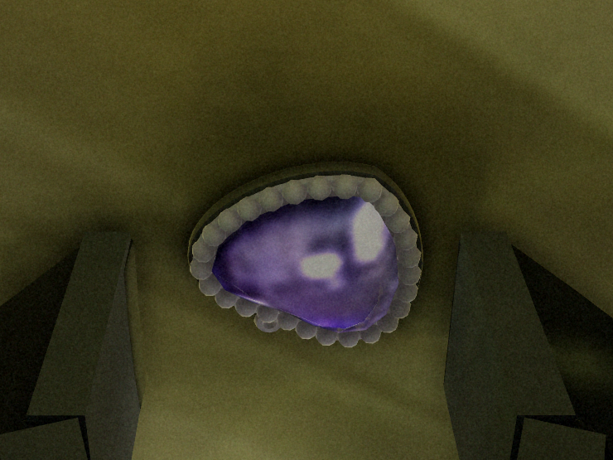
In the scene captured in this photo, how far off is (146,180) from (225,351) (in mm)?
35

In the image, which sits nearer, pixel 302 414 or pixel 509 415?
pixel 509 415

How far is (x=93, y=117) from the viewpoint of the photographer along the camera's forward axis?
0.418 feet

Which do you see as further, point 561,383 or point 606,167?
point 606,167

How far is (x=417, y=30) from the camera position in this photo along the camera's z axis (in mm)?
120

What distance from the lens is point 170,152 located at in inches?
5.17

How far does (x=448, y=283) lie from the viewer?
0.147 m

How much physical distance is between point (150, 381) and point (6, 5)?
6.8 cm

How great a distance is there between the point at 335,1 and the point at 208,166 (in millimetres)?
29

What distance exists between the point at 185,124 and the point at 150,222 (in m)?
0.018

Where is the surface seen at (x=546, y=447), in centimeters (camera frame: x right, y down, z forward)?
(2.3, 2.1, 9.8)

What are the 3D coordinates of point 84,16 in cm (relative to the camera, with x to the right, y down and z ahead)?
(-2.7, -2.6, 11.8)

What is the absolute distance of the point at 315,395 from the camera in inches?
6.42

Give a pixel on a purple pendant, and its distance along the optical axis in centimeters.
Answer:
[349,230], 13.2 centimeters

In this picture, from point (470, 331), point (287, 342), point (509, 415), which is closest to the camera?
point (509, 415)

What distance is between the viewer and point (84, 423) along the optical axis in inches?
3.99

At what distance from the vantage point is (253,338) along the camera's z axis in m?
0.154

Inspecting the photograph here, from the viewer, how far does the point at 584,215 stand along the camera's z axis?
0.139m
